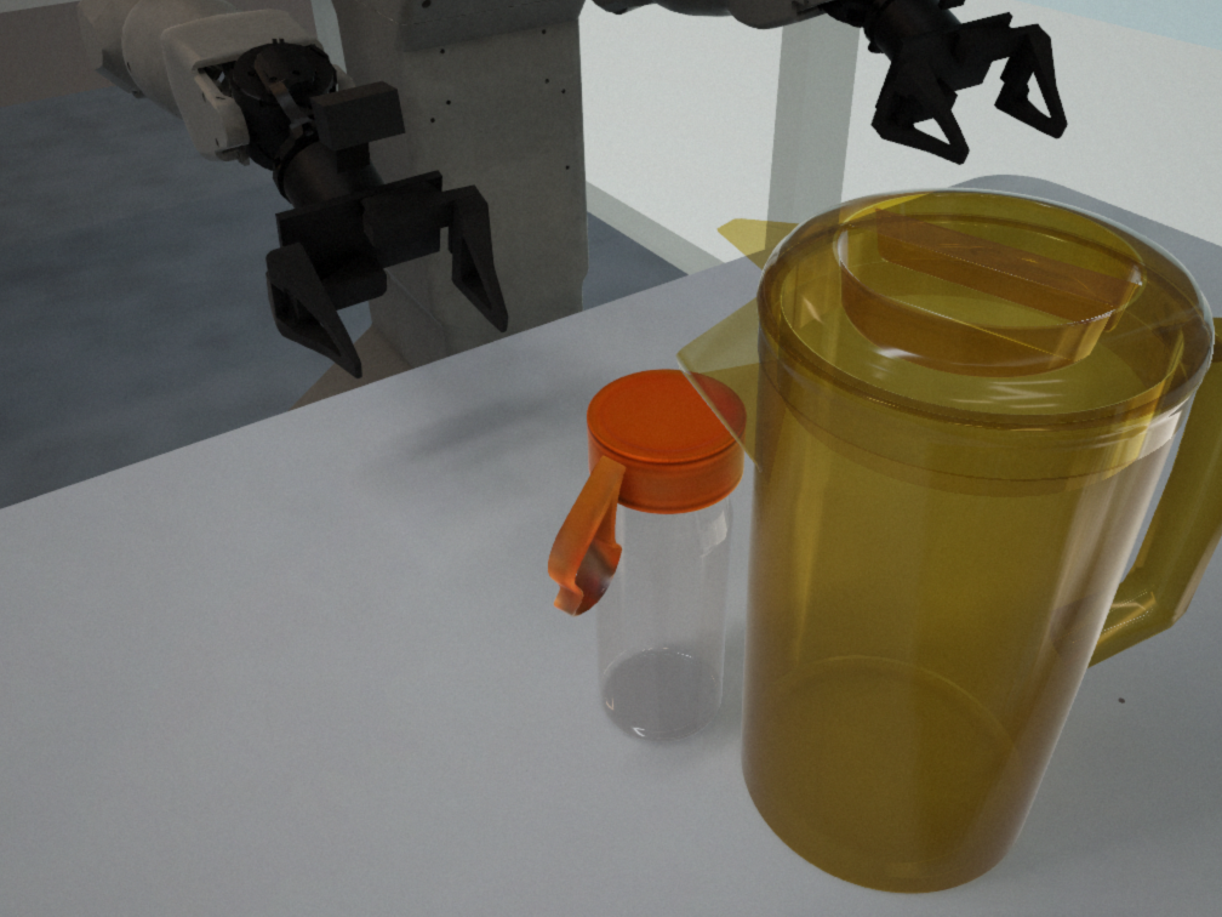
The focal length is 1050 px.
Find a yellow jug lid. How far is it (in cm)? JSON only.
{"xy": [912, 289], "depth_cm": 36.8}
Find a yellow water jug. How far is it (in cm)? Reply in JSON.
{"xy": [872, 719], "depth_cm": 39.9}
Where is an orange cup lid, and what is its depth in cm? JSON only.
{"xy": [634, 434], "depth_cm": 43.6}
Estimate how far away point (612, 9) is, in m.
1.23
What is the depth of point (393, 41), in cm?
89.3
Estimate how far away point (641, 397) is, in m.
0.46
